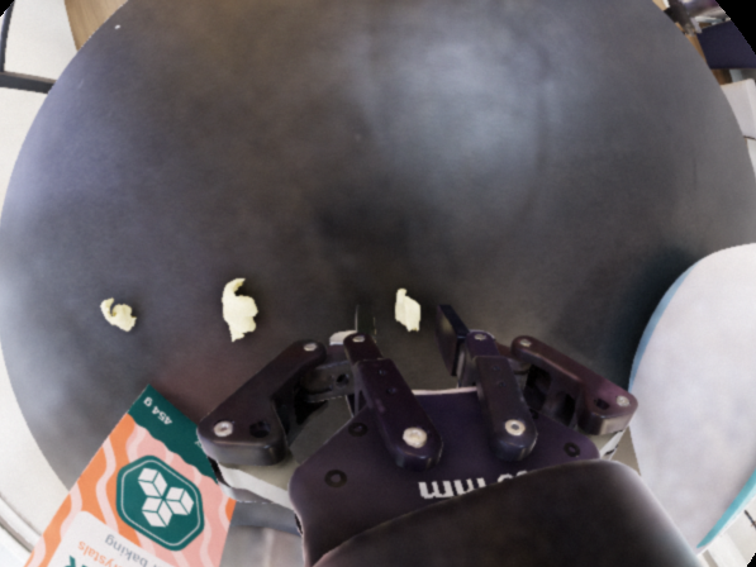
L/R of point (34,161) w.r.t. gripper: left
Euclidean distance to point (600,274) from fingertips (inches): 5.5
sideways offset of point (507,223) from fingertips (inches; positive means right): 2.3
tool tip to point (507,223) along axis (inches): 0.3
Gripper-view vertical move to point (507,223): up
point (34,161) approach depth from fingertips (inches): 0.4
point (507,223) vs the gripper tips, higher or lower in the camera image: higher
